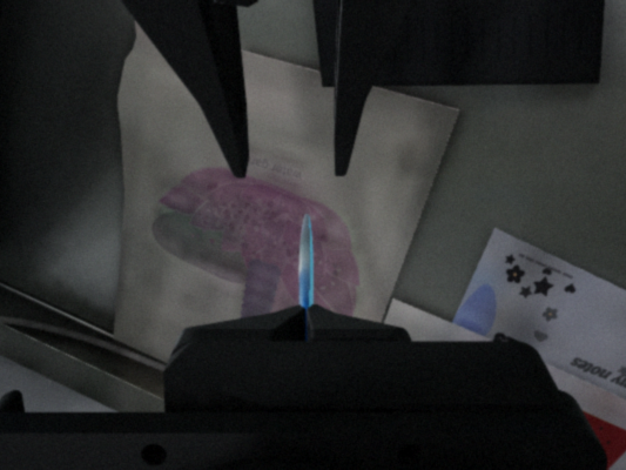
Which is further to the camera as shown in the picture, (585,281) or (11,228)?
(11,228)

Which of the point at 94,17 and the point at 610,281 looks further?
the point at 94,17

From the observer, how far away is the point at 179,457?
115 mm

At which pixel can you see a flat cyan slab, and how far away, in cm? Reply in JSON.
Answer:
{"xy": [308, 279], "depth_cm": 22.4}

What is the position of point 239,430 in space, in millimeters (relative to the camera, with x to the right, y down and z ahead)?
(-11, 30, 114)

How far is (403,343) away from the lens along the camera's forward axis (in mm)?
137

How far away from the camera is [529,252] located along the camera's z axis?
0.46 metres

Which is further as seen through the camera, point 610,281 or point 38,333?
point 38,333

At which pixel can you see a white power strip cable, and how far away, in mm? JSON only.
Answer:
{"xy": [150, 363], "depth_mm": 621}

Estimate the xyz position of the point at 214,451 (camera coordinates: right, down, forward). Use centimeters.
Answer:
(-1.5, 3.4, 11.4)

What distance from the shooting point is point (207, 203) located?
53.8cm

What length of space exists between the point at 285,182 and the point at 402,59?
0.448 ft

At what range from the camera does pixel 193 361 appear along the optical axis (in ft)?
0.44

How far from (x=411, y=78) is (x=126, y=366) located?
14.38 inches

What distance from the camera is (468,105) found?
0.43m

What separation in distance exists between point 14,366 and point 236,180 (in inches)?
11.47

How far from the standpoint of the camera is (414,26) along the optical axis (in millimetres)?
392

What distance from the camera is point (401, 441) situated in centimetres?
11.3

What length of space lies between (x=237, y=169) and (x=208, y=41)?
0.164 feet
